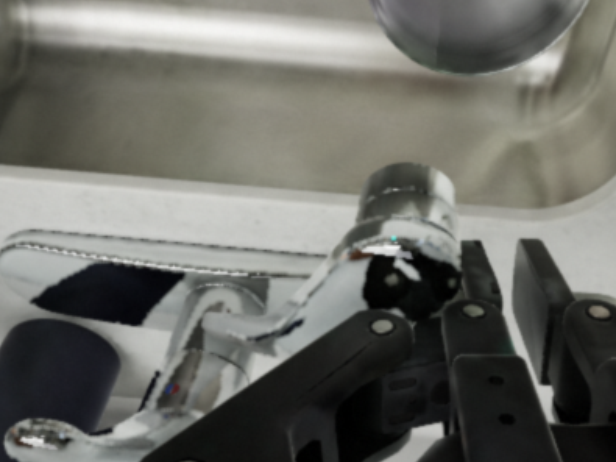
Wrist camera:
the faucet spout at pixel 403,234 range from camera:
12 cm.
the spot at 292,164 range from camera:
35 cm.
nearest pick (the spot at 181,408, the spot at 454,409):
The spot at 454,409.
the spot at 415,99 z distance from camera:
40 cm.
